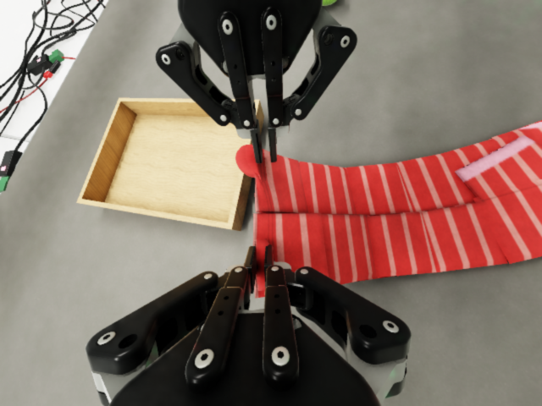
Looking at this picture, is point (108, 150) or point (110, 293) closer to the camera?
point (110, 293)

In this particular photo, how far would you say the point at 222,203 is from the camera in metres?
0.29

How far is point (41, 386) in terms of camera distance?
0.890ft

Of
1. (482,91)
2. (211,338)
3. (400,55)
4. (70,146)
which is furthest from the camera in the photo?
(70,146)

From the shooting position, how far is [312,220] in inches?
7.19

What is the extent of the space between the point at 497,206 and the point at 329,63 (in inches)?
10.98

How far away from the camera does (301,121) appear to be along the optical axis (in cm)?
30.1

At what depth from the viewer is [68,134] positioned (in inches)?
15.46

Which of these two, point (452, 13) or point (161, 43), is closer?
point (452, 13)

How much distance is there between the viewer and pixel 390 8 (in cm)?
32.4

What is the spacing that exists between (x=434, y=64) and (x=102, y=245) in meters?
0.65

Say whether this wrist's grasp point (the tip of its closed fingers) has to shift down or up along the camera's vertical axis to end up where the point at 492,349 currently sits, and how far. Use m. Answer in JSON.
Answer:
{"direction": "down", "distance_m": 0.118}

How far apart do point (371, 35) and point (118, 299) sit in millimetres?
641

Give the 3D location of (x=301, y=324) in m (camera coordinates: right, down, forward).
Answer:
(0.014, 0.055, 0.078)

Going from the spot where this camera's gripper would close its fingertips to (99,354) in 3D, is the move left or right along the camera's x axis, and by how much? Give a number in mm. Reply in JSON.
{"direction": "left", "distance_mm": 54}

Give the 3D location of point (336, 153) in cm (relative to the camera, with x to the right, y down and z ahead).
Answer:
(10.6, -8.0, 27.8)

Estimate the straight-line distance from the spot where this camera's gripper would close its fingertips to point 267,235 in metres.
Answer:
0.02

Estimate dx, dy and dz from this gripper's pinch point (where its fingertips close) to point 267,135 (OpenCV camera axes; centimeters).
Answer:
(0.2, -16.9, 14.7)

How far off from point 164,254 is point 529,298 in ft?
1.60

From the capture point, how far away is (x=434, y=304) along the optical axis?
0.699ft

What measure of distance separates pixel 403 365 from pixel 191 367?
0.08 metres

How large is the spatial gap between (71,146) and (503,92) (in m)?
0.80

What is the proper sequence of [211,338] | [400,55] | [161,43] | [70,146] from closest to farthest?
[211,338] < [400,55] < [70,146] < [161,43]

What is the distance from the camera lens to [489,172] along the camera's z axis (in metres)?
0.22

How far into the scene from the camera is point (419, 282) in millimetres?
221

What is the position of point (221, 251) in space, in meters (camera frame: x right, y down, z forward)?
(-0.079, 0.077, 0.272)

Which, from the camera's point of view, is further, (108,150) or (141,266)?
(108,150)
